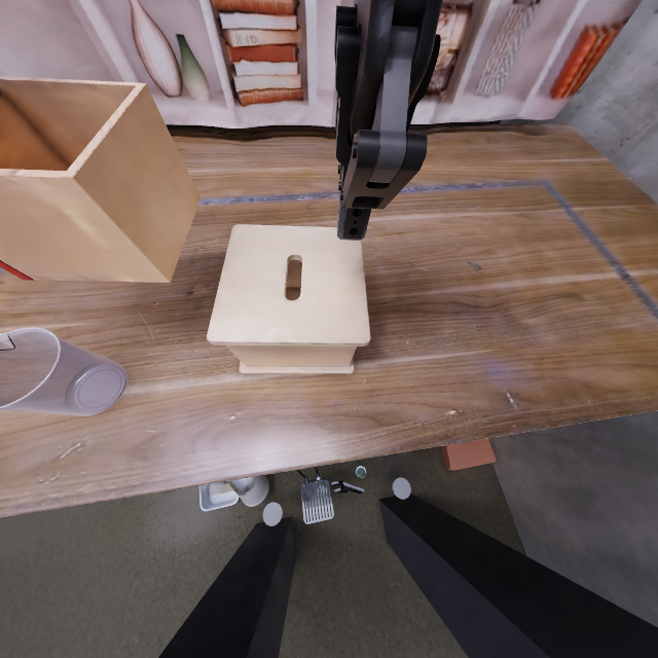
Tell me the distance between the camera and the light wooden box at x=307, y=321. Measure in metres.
Looks like 0.221 m.
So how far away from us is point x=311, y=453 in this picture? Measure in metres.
The camera is 0.271 m from point x=311, y=453.
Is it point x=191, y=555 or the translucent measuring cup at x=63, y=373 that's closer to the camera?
The nearer one is the translucent measuring cup at x=63, y=373.
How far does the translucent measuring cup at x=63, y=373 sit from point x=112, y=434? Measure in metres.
0.097 m or so.
